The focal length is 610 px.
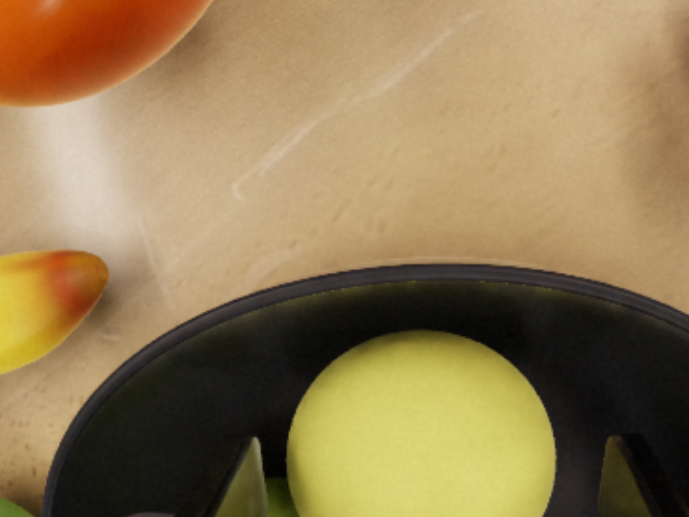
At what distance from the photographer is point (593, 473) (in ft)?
0.520

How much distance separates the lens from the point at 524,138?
143 millimetres

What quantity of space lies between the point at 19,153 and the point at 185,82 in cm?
5.8

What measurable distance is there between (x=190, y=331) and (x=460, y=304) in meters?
0.069

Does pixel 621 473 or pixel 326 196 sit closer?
pixel 621 473

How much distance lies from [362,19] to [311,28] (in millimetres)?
13

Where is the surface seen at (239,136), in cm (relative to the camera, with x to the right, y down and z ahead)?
(-2.7, -3.0, 15.2)

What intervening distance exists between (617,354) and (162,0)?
4.80 inches

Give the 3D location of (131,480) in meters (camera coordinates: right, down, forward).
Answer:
(-0.052, 0.054, 0.138)

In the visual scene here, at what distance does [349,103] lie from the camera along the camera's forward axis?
147mm

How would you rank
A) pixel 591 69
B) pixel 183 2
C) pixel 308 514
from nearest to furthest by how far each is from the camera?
1. pixel 183 2
2. pixel 308 514
3. pixel 591 69

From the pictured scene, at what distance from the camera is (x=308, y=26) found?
0.471 ft

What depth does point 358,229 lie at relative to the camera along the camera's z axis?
15.4cm

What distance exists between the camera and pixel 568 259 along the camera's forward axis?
0.149 metres

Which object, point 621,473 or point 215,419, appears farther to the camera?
point 215,419

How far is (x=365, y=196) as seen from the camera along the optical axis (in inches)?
5.97

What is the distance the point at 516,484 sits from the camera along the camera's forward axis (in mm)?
106
